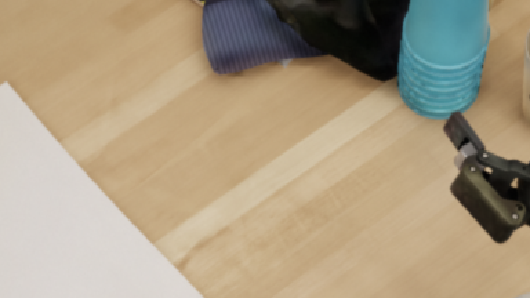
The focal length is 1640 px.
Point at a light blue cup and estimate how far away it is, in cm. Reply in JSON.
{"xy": [453, 39], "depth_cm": 138.3}
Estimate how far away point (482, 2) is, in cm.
135.7
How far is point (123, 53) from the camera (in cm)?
151.4
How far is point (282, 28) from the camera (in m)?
1.511
